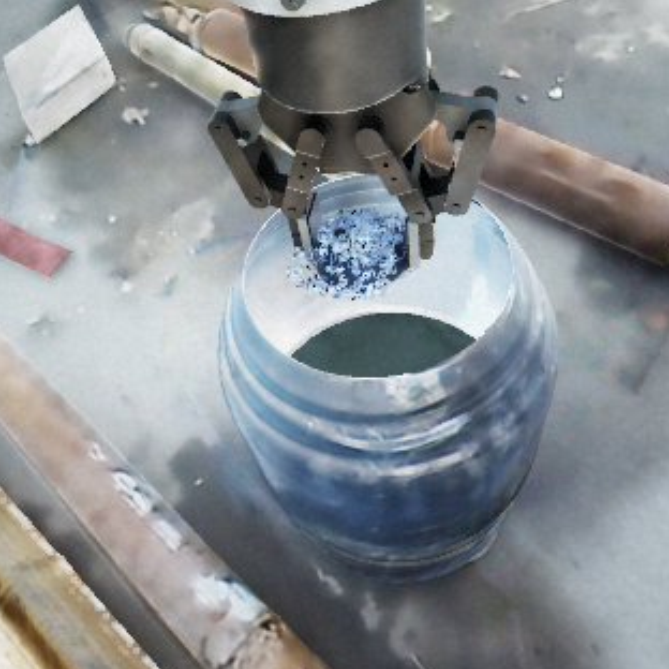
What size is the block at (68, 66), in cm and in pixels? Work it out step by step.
Actual size ≈ 17.3 cm
Opposite edges: (17, 102), (100, 44)
Apparent size = √((100 − 17)² + (102 − 44)²) = 101 px
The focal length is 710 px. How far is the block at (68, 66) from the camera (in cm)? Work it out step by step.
Distance from the camera = focal length × actual size ÷ apparent size = 710 × 17.3 ÷ 101 = 121.6 cm
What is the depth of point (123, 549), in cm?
67.5
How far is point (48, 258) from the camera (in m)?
0.993
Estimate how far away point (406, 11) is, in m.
0.271
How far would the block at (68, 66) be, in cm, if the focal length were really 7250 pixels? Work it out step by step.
Distance from the camera = focal length × actual size ÷ apparent size = 7250 × 17.3 ÷ 101 = 1241.8 cm
